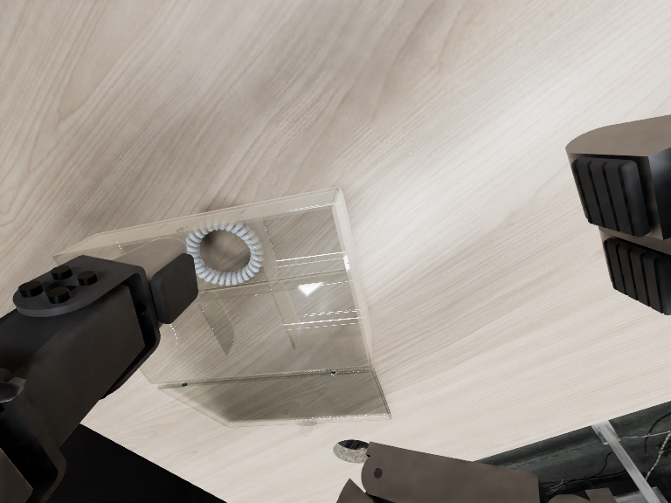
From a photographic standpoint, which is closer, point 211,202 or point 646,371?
point 211,202

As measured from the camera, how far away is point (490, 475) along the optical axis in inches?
3.23

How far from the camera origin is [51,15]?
0.162 m

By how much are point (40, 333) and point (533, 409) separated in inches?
14.08

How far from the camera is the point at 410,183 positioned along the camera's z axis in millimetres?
189

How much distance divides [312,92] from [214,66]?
5.6 cm

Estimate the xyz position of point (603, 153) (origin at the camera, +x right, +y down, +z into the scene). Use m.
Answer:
(0.064, -0.023, 0.071)

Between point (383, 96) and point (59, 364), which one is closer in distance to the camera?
point (59, 364)

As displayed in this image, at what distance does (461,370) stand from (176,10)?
32.2cm

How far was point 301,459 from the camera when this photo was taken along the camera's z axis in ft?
1.191

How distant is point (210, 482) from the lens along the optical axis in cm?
41.3

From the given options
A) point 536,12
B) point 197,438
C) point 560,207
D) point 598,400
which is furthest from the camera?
point 197,438

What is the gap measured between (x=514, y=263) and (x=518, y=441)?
22.1cm

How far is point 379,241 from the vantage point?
8.29 inches

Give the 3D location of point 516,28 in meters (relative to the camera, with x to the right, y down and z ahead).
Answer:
(0.089, -0.110, 0.147)

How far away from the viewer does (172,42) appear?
0.535 ft

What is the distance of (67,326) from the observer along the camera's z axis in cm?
6.6

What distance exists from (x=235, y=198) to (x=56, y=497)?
130.1cm

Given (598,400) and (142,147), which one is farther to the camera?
(598,400)

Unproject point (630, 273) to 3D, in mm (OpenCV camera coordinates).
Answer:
(87, 7, 88)

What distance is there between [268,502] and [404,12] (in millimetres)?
570

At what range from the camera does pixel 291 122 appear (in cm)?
17.8

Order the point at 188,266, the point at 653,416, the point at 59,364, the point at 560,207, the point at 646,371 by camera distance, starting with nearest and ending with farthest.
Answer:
the point at 59,364
the point at 188,266
the point at 560,207
the point at 646,371
the point at 653,416
